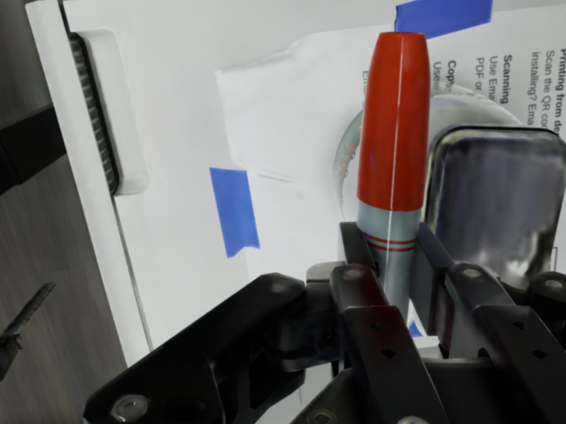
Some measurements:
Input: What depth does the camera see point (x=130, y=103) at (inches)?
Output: 13.0
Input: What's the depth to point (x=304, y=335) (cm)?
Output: 12.2
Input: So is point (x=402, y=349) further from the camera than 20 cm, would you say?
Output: no
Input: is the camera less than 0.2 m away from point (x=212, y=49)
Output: no
